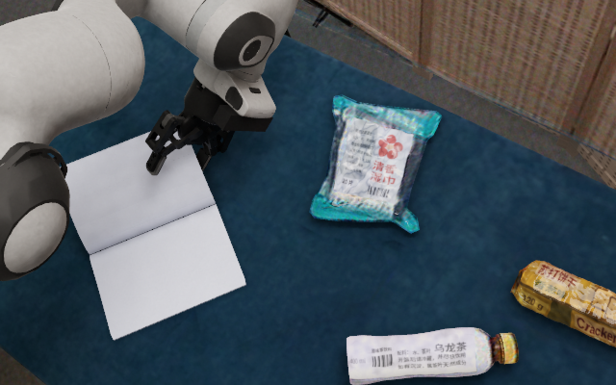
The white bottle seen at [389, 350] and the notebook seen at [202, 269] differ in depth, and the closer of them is the white bottle.
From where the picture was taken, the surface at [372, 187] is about 103.8 cm away.
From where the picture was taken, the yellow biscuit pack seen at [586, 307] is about 89.7 cm away.
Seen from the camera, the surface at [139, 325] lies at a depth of 101.3 cm.
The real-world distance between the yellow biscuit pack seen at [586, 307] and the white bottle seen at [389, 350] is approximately 26.3 cm.
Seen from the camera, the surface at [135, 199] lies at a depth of 107.0 cm.
